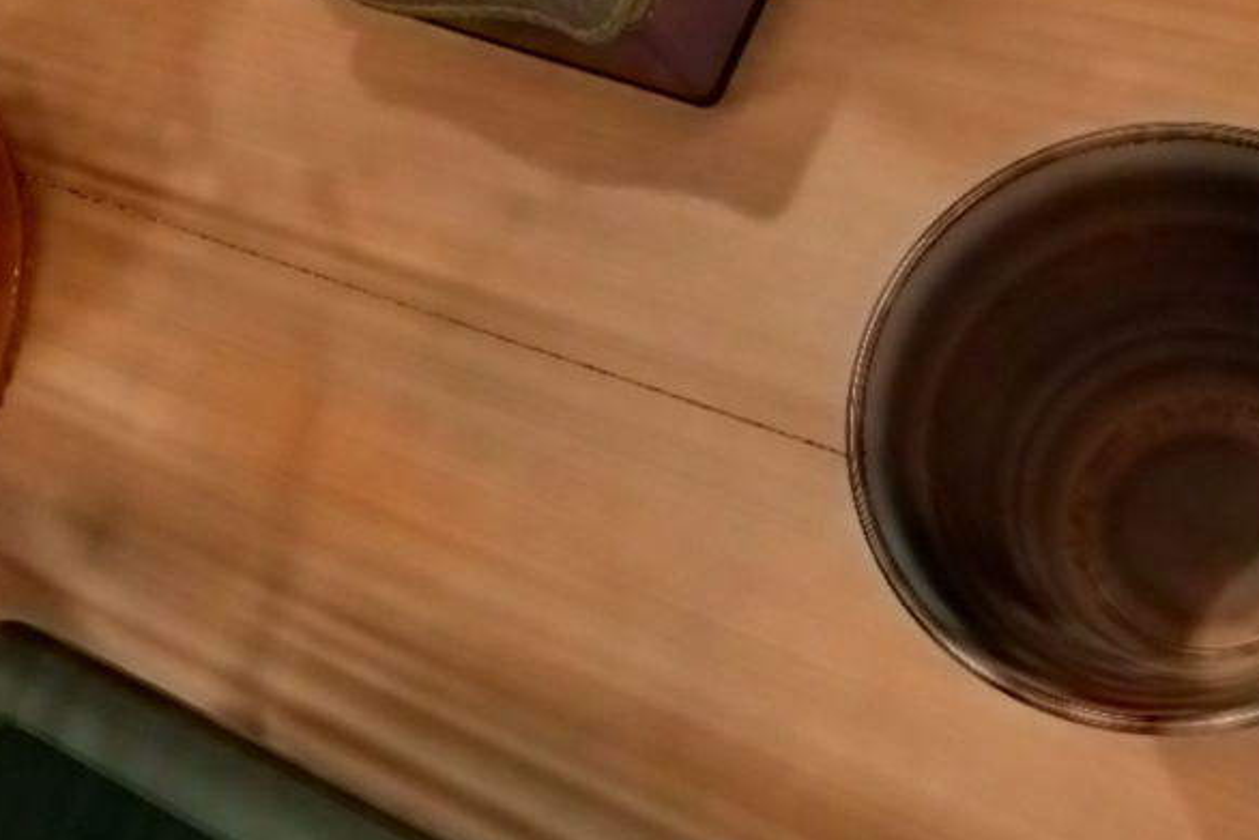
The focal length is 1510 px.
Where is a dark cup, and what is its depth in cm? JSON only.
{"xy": [1178, 546], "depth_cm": 27.2}
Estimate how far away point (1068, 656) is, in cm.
21.9
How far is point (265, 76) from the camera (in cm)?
38.6
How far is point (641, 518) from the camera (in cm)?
31.7
